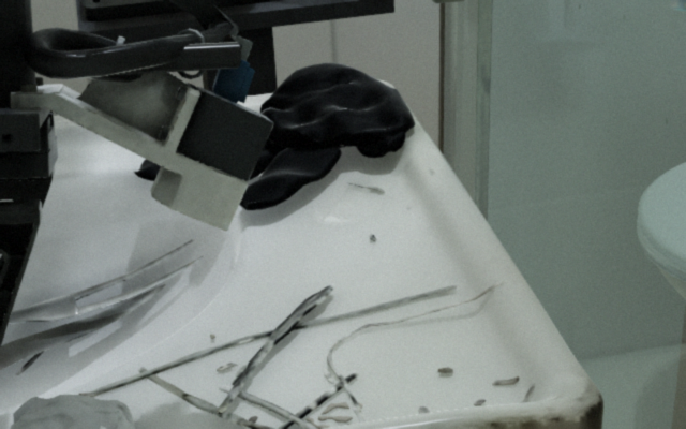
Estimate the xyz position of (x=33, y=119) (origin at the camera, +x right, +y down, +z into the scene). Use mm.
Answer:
(-103, -32, 437)

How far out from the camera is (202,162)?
0.484 metres

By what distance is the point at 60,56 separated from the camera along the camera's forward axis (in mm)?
446

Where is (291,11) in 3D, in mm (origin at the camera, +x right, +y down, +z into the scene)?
(-37, -144, 930)

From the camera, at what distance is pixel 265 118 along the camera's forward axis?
49.0 centimetres

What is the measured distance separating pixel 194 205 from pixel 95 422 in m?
0.087

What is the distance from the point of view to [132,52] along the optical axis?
1.499ft

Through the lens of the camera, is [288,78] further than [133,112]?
Yes

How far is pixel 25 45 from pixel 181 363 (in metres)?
0.159

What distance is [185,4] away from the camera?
1.648ft

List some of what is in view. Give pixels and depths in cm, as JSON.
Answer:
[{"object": "thin grey-brown strip", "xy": [192, 401], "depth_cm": 52.4}, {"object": "thin dark strip", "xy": [313, 407], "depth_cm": 51.1}, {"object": "thin curved strand", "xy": [329, 360], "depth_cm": 54.0}, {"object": "black glove", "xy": [351, 112], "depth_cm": 71.0}, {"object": "dark sealant strip", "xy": [287, 326], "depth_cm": 56.2}]

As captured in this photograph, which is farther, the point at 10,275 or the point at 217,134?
the point at 217,134

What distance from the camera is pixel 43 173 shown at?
1.598ft

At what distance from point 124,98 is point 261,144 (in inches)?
2.09

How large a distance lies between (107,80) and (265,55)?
0.495 meters

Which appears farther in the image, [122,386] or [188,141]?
[122,386]

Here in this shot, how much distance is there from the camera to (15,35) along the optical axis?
46.4 cm

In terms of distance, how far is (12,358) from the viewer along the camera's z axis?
2.226 feet
